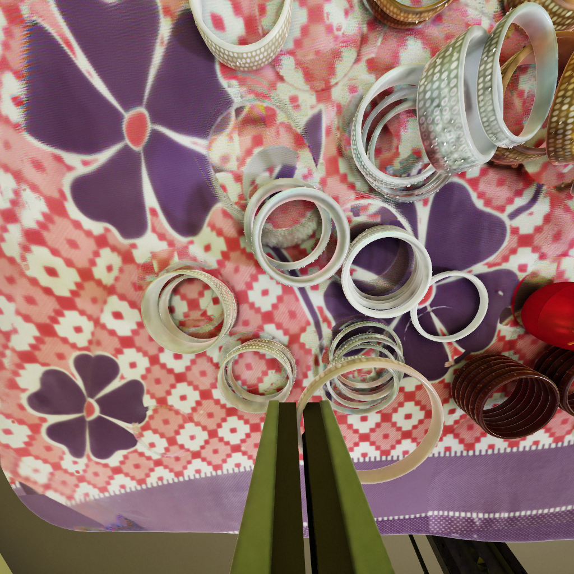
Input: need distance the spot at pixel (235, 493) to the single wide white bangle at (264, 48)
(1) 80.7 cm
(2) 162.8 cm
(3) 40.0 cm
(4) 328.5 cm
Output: 3
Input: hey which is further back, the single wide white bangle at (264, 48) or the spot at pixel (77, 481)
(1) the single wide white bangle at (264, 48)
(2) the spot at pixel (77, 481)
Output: 2
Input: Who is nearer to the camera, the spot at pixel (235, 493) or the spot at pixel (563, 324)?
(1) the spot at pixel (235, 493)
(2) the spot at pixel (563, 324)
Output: 2
